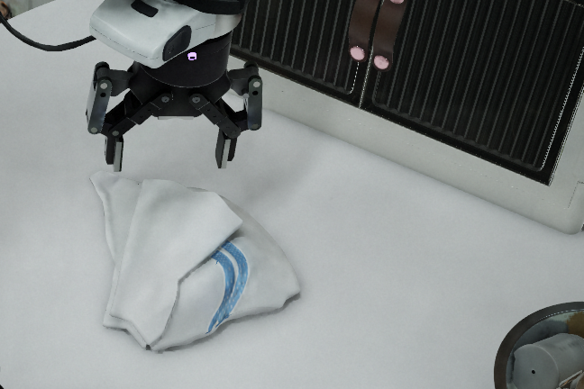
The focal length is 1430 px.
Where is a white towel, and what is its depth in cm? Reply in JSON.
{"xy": [202, 268], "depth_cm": 118.6}
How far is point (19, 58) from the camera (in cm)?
145.8
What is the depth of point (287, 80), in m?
1.407
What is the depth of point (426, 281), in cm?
129.1
